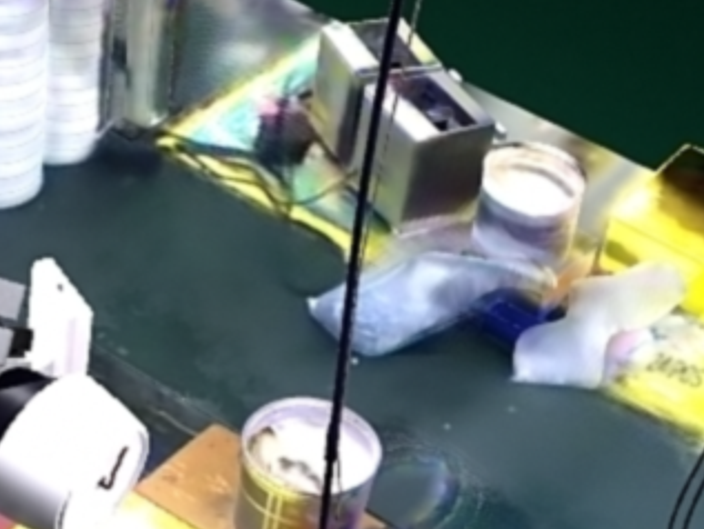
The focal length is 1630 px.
[request] need distance the round housing at (89, 450) to the plastic bag at (640, 298)
A. 1.36 metres
B. 0.95 metres
[reply] B.
[request] From this vantage point, how far off is the round housing at (89, 450)?
A. 1.07 metres
B. 0.20 metres
C. 0.61 metres
D. 0.34 metres
[reply] A.
[request] Pick the farther one: pixel (303, 445) or pixel (431, 150).
A. pixel (303, 445)
B. pixel (431, 150)
[reply] B.
